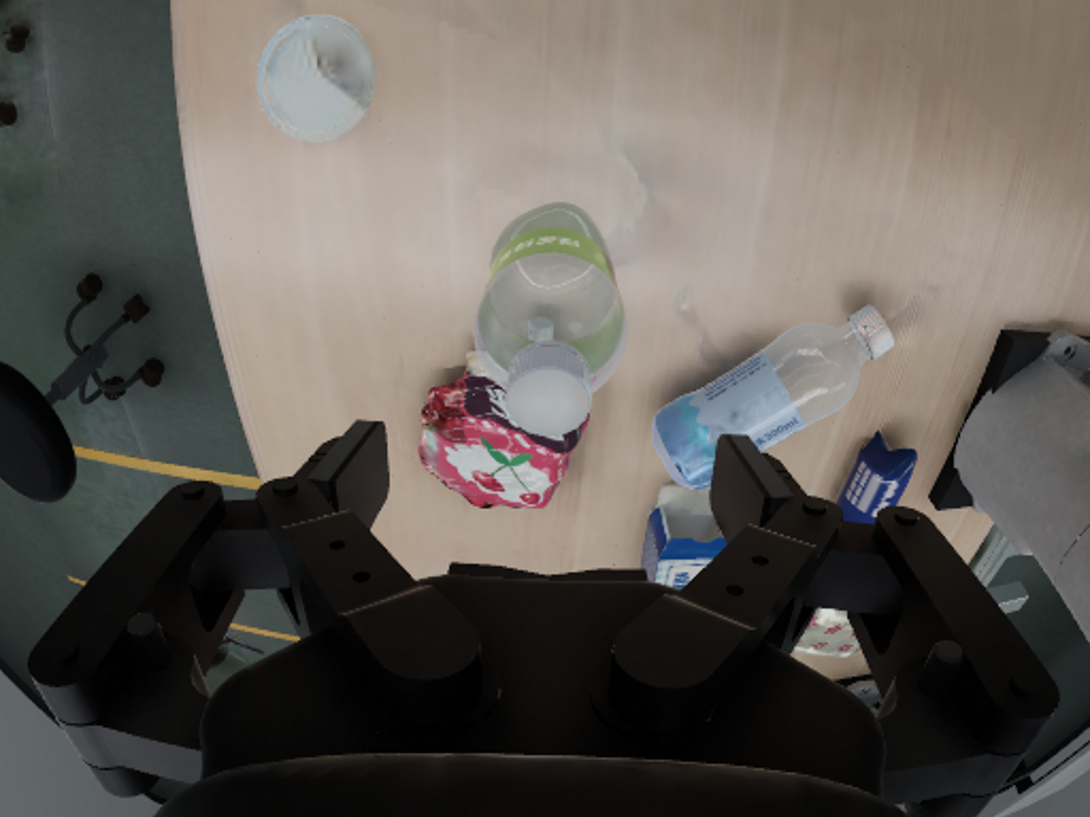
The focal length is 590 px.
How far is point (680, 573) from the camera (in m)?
0.410
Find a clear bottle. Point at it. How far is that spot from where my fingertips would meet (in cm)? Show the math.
Where the fingertips would meet: at (551, 454), depth ≈ 15.3 cm
Clear bottle: at (580, 307), depth ≈ 22.2 cm
Ahead = object depth - fingertip depth = 22.2 - 15.3 = 6.9 cm
Right of the fingertips ≈ 1.0 cm
Down from the fingertips ≈ -4.3 cm
Total distance = √(ahead² + right² + down²) = √(6.9² + 1.0² + (-4.3)²) = 8.2 cm
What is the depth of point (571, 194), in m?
0.325
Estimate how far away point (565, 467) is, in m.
0.385
